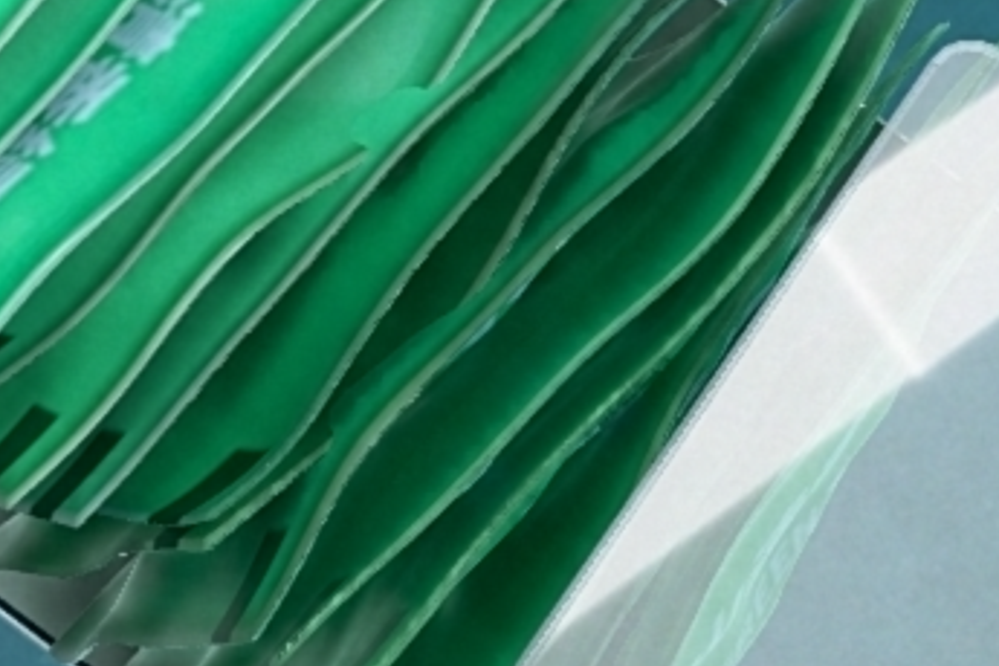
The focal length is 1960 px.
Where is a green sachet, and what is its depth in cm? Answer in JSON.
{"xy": [635, 131], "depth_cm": 17.4}
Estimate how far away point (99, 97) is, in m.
0.186
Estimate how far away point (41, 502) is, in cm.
17.1
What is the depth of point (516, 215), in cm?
16.8
